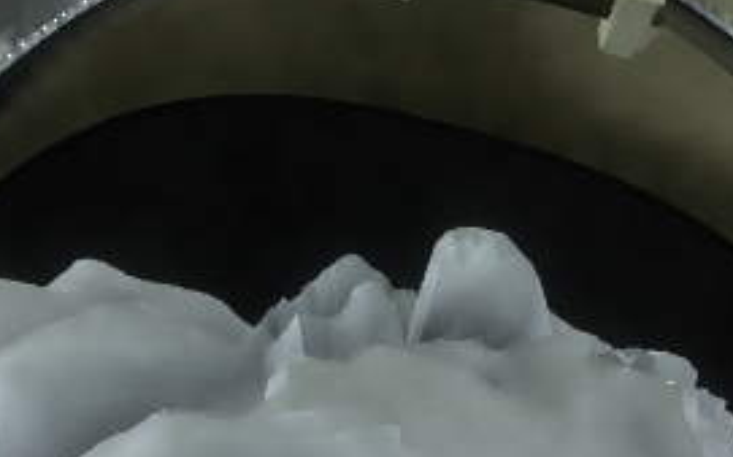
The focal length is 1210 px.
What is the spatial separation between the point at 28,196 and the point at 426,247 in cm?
5.6

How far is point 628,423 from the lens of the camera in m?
0.07

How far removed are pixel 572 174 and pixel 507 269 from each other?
6.1 centimetres

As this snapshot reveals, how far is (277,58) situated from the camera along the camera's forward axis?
159 millimetres

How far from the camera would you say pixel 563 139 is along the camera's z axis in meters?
0.16

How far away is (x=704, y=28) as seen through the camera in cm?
11.1

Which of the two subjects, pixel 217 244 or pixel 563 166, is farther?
pixel 217 244

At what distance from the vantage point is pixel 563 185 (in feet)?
0.45

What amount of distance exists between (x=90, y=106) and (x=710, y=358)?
8.4cm

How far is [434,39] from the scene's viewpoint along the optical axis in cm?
15.1

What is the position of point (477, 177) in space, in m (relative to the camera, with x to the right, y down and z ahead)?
(0.013, -0.006, 0.141)

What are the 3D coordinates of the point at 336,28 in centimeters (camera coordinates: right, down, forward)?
(-0.4, -2.5, 15.2)

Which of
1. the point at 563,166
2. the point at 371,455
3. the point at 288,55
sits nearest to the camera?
the point at 371,455

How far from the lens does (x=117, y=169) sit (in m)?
0.14

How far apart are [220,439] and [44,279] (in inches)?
4.12

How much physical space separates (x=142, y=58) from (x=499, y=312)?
0.291ft

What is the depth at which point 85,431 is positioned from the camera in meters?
0.06

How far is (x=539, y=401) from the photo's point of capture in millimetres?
64

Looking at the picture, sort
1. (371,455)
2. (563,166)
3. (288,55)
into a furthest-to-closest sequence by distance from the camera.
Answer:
(288,55) → (563,166) → (371,455)

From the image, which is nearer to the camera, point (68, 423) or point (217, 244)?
point (68, 423)

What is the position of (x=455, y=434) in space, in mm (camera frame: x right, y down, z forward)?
(4, 10, 57)
